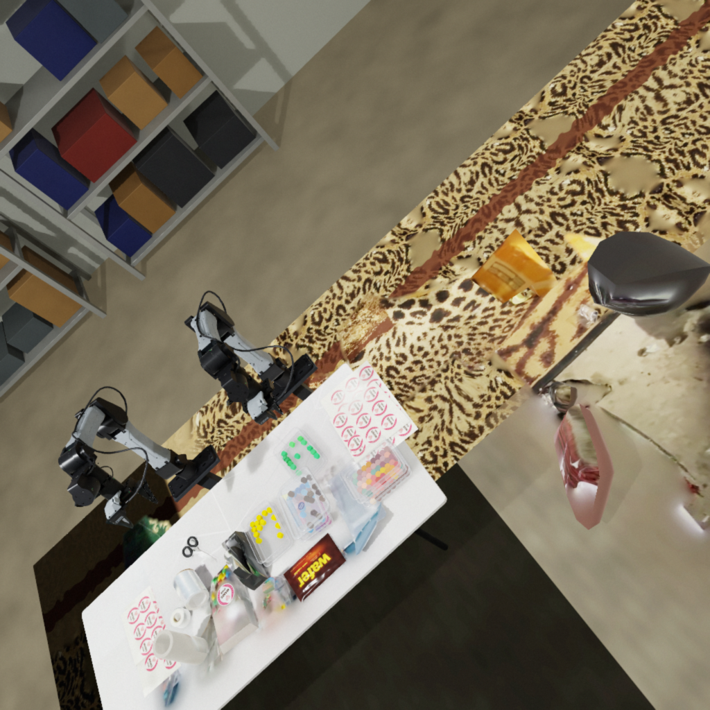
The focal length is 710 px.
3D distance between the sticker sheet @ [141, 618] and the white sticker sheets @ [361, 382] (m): 1.03
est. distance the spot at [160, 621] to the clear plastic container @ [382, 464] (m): 0.90
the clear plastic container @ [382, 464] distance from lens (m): 1.98
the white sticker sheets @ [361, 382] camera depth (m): 2.24
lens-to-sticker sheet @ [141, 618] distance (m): 2.25
